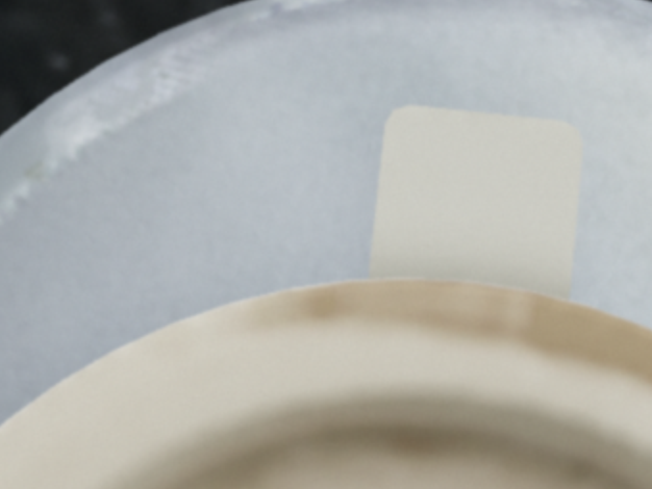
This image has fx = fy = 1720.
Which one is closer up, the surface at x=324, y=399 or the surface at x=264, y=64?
surface at x=324, y=399
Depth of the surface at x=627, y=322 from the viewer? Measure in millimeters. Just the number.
106
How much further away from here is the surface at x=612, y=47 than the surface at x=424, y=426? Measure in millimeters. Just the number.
68
